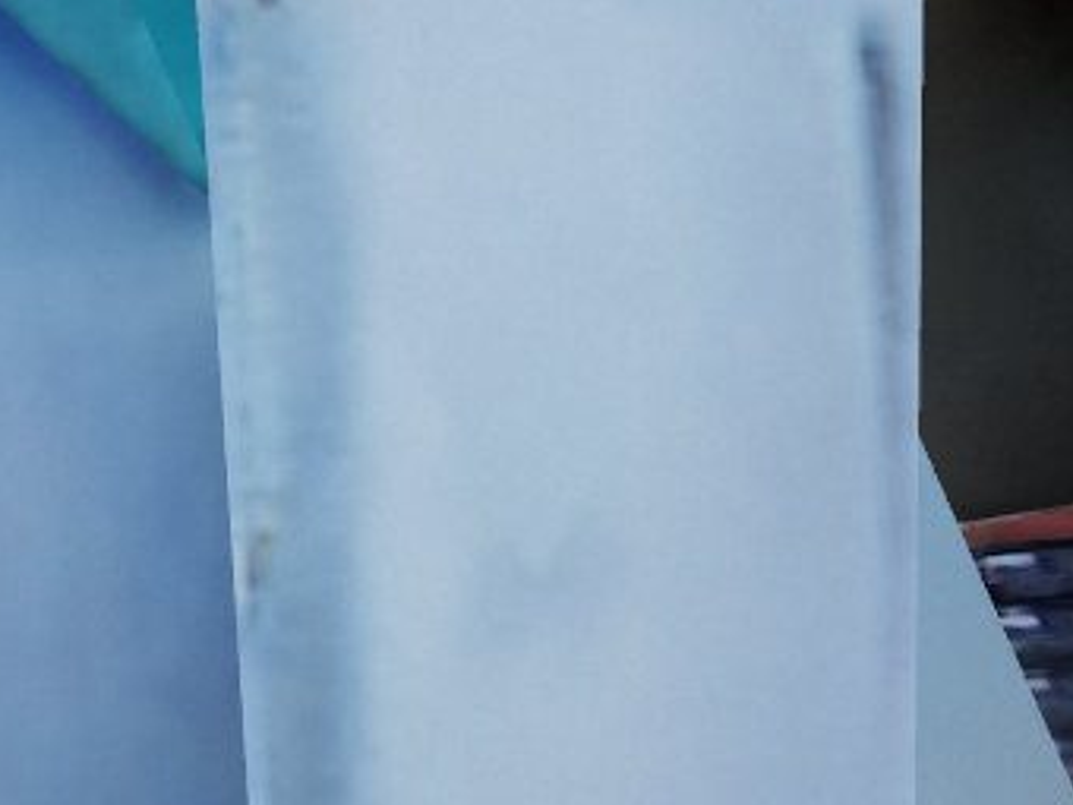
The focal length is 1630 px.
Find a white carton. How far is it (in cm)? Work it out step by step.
Location: (481, 320)
Edges: (231, 527), (918, 527)
Size in pixels = 918 − 231 = 687 px
Physical size ≈ 5.7 cm
Distance = focal length × physical size ÷ size in pixels = 1630 × 5.7 ÷ 687 = 13.5 cm
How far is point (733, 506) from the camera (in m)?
0.136
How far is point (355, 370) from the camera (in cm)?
13.5
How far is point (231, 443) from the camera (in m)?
0.133
